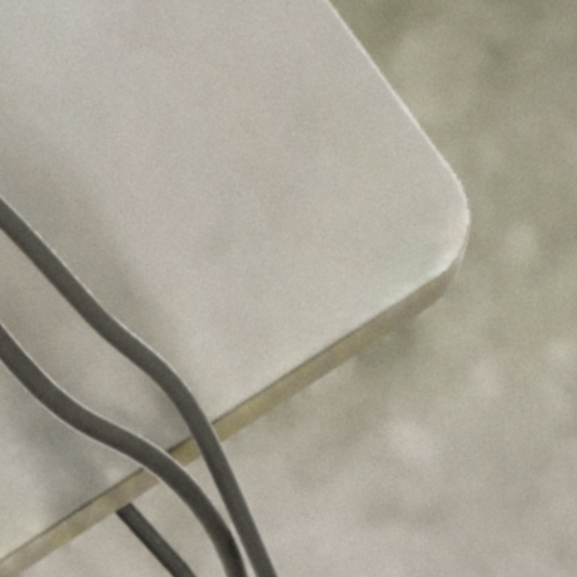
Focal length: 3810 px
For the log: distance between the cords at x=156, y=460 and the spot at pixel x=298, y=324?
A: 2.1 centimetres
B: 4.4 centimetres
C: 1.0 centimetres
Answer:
B
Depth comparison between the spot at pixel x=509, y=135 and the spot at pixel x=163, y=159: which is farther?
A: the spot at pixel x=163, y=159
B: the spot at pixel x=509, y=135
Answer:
B
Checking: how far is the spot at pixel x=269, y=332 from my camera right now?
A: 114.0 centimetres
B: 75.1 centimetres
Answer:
B
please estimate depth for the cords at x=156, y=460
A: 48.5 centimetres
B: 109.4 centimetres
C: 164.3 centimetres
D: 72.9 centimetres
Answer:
D
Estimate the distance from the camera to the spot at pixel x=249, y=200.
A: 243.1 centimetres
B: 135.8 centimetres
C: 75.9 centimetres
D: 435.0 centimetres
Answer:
C
